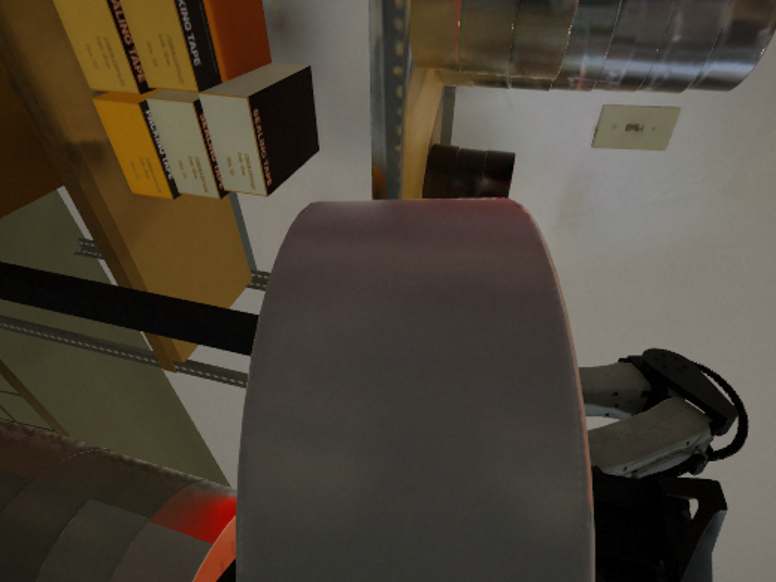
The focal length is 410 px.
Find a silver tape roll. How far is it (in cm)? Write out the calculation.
Pixel: (373, 487)
Edge pixels: (242, 428), (586, 428)
Size in pixels = 586 - 242 = 344 px
Real size: about 5.1 cm
Distance from the camera = focal length * real size / size in pixels = 410 * 5.1 / 344 = 6.1 cm
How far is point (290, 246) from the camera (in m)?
0.080
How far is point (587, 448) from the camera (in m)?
0.061
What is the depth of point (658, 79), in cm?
51.3
